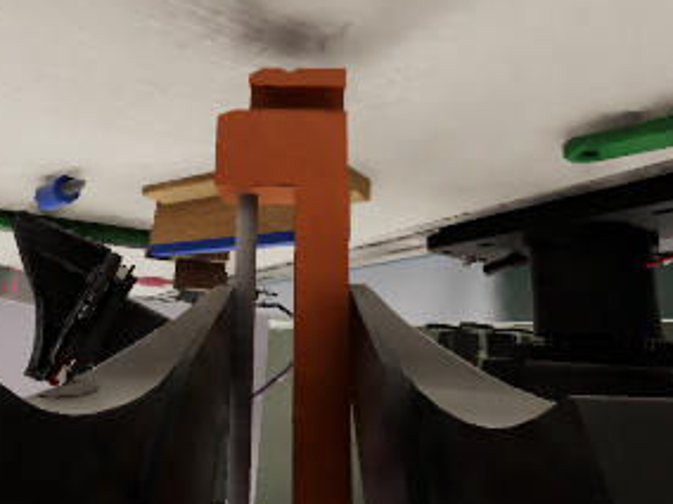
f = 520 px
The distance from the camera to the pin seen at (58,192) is 284 millimetres.
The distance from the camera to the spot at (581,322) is 286 millimetres.
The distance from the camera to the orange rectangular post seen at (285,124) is 139 millimetres.
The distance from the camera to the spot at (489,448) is 50 millimetres.
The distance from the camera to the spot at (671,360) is 277 millimetres.
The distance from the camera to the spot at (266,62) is 167 millimetres.
